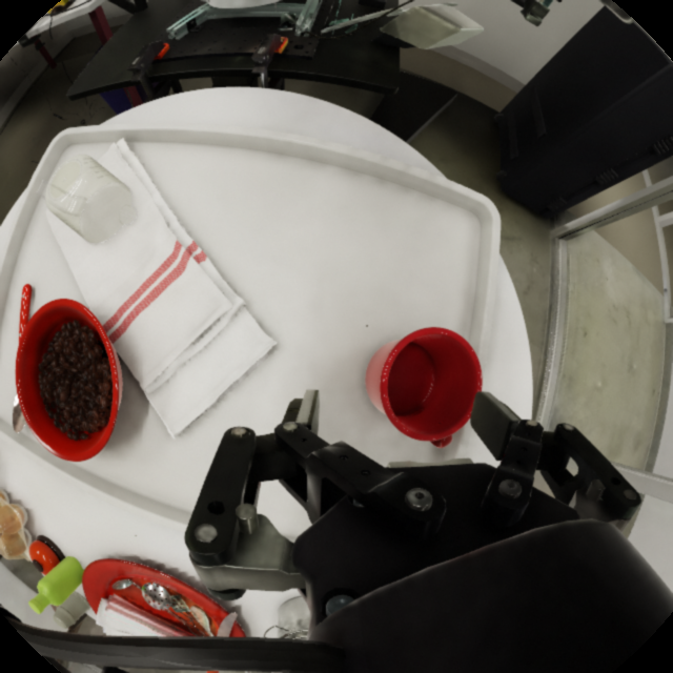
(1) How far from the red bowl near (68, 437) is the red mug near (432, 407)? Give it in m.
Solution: 0.390 meters
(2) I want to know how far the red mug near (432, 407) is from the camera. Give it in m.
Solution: 0.285 meters
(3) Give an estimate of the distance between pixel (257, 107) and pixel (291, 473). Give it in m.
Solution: 0.415 meters
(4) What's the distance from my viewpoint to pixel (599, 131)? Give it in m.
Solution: 0.586 meters
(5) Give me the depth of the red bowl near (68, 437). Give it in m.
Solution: 0.216 meters
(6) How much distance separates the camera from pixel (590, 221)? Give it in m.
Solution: 0.948 meters
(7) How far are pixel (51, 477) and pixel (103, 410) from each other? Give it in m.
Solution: 0.187 meters
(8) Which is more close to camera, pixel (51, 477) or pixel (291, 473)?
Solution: pixel (291, 473)
